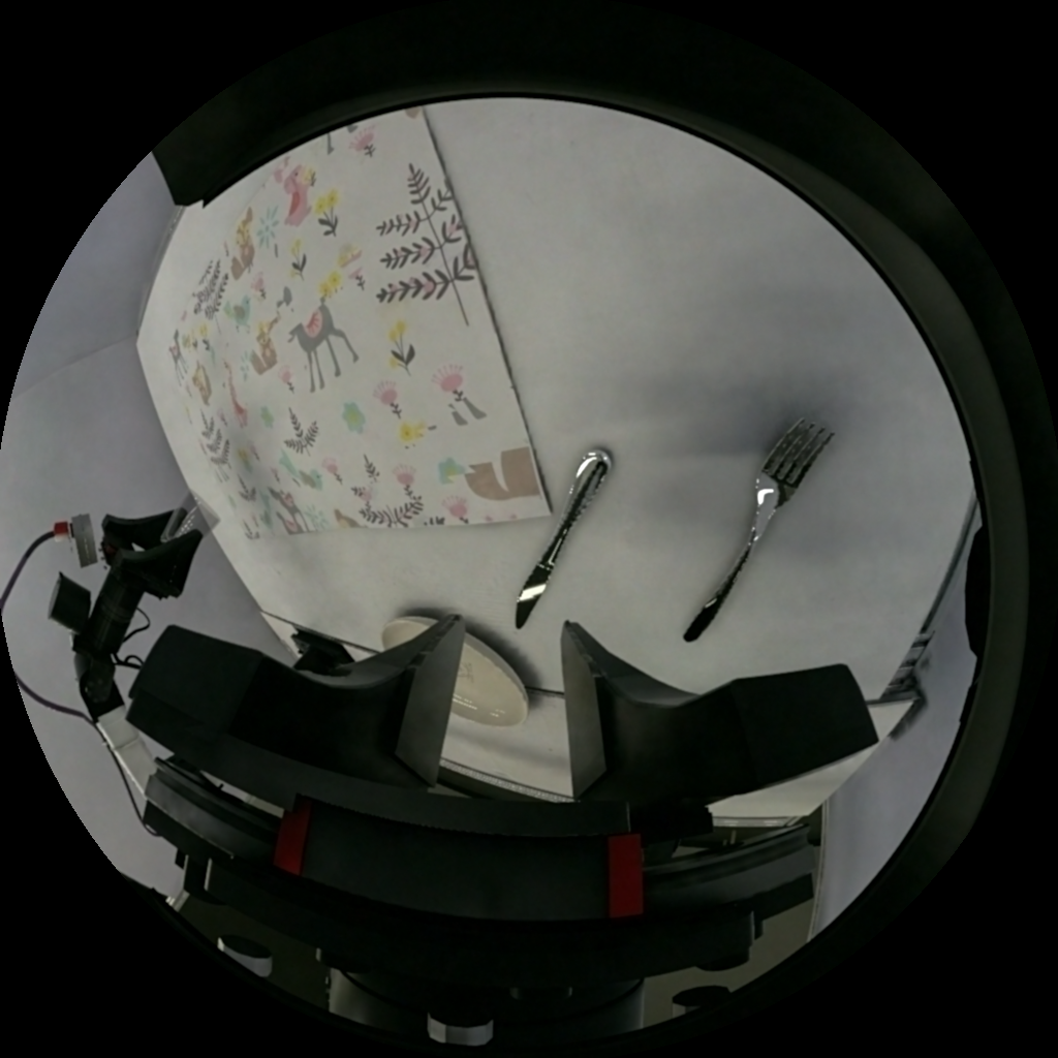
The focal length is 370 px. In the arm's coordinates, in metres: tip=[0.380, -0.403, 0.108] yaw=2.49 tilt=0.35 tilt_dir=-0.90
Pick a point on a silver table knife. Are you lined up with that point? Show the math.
Silver table knife: at (533, 586)
Spot straight below the gripper: (582, 488)
Offset right in the image ≈ -0.027 m
Offset up in the image ≈ -0.097 m
Image right, in the arm's axes = (cos(yaw), sin(yaw)) = (cos(2.49), sin(2.49)) = (-0.795, 0.606)
Image up, in the arm's axes = (-sin(yaw), cos(yaw)) = (-0.606, -0.795)
Move = offset right · image right + offset up · image up = -0.027 · (-0.795, 0.606) + (-0.097) · (-0.606, -0.795) = (0.080, 0.061) m
Target = tip + move = (0.380, -0.403) + (0.080, 0.061) = (0.460, -0.342) m
Length of the move = √(0.080² + 0.061²) = 0.101 m
Lined up (within 0.02 m)? 0.101 ≥ 0.02, so no
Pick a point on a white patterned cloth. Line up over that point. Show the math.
White patterned cloth: at (370, 368)
Spot straight below the gripper: (582, 488)
Offset right in the image ≈ -0.162 m
Offset up in the image ≈ 0.059 m
Image right, in the arm's axes = (cos(yaw), sin(yaw)) = (cos(2.49), sin(2.49)) = (-0.795, 0.606)
Image up, in the arm's axes = (-sin(yaw), cos(yaw)) = (-0.606, -0.795)
Move = offset right · image right + offset up · image up = -0.162 · (-0.795, 0.606) + 0.059 · (-0.606, -0.795) = (0.093, -0.145) m
Target = tip + move = (0.380, -0.403) + (0.093, -0.145) = (0.473, -0.548) m
Length of the move = √(0.093² + (-0.145)²) = 0.172 m
Lined up to begin with (within 0.02 m)? 0.172 ≥ 0.02, so no
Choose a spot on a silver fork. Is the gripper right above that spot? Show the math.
Silver fork: at (780, 494)
Spot straight below the gripper: (582, 488)
Offset right in the image ≈ 0.116 m
Offset up in the image ≈ 0.028 m
Image right, in the arm's axes = (cos(yaw), sin(yaw)) = (cos(2.49), sin(2.49)) = (-0.795, 0.606)
Image up, in the arm's axes = (-sin(yaw), cos(yaw)) = (-0.606, -0.795)
Move = offset right · image right + offset up · image up = 0.116 · (-0.795, 0.606) + 0.028 · (-0.606, -0.795) = (-0.109, 0.048) m
Target = tip + move = (0.380, -0.403) + (-0.109, 0.048) = (0.271, -0.355) m
Length of the move = √((-0.109)² + 0.048²) = 0.119 m
Lined up (within 0.02 m)? 0.119 ≥ 0.02, so no
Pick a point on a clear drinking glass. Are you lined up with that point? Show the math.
Clear drinking glass: at (193, 512)
Spot straight below the gripper: (582, 488)
Offset right in the image ≈ -0.419 m
Offset up in the image ≈ -0.077 m
Image right, in the arm's axes = (cos(yaw), sin(yaw)) = (cos(2.49), sin(2.49)) = (-0.795, 0.606)
Image up, in the arm's axes = (-sin(yaw), cos(yaw)) = (-0.606, -0.795)
Move = offset right · image right + offset up · image up = -0.419 · (-0.795, 0.606) + (-0.077) · (-0.606, -0.795) = (0.380, -0.193) m
Target = tip + move = (0.380, -0.403) + (0.380, -0.193) = (0.760, -0.596) m
Length of the move = √(0.380² + (-0.193)²) = 0.426 m
Lined up (within 0.02 m)? 0.426 ≥ 0.02, so no
